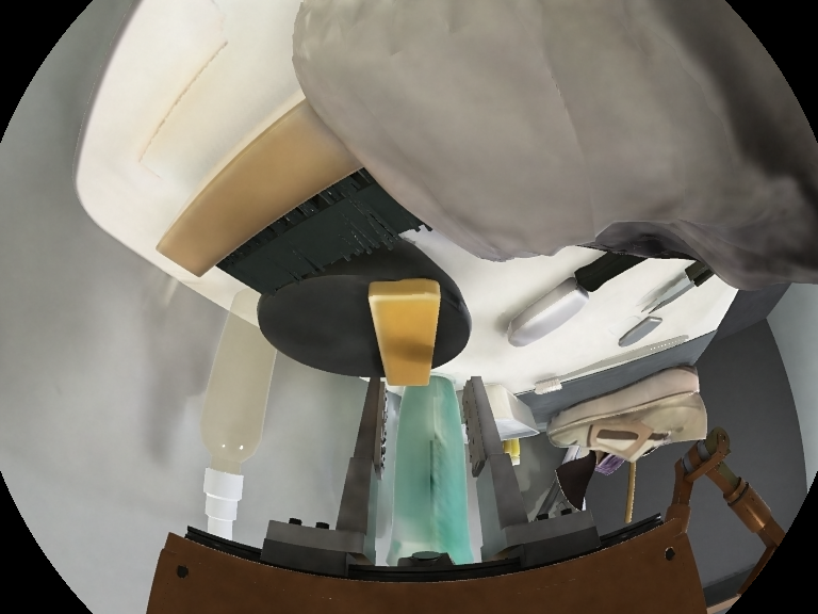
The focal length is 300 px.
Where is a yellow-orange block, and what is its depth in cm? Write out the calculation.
Location: (404, 311)
Edge pixels: (376, 332), (435, 332)
Span in the image = 435 - 376 = 59 px
Actual span ≈ 2.2 cm
Distance from the camera = focal length · actual span / span in the image = 300 · 2.2 / 59 = 11.2 cm
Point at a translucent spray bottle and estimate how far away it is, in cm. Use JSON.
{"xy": [235, 403], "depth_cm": 12.9}
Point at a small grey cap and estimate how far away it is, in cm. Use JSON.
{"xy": [641, 330], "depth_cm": 20.3}
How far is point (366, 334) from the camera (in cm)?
12.8
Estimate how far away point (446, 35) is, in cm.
2.0
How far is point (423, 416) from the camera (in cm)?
25.2
